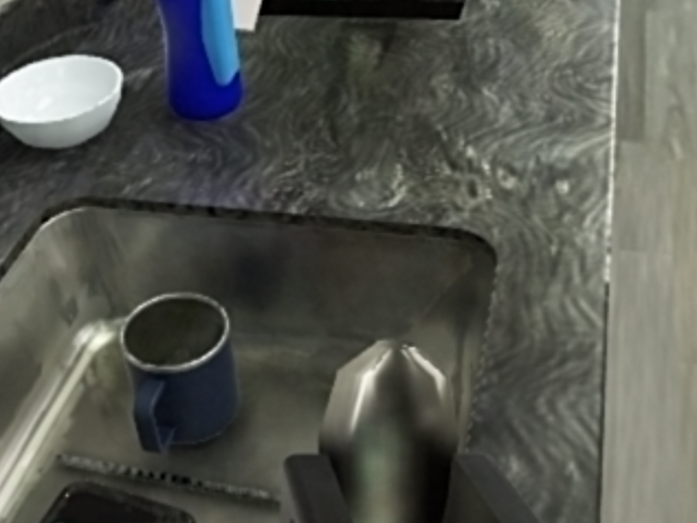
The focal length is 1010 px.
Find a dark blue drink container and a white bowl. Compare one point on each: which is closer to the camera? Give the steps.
Dark blue drink container: at (192, 343), depth: about 88.4 cm
White bowl: at (47, 97), depth: about 102.5 cm
Comparison: 88.4 < 102.5
Closer: dark blue drink container
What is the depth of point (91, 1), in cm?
117.1
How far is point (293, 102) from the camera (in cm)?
99.5
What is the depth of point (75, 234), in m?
0.923
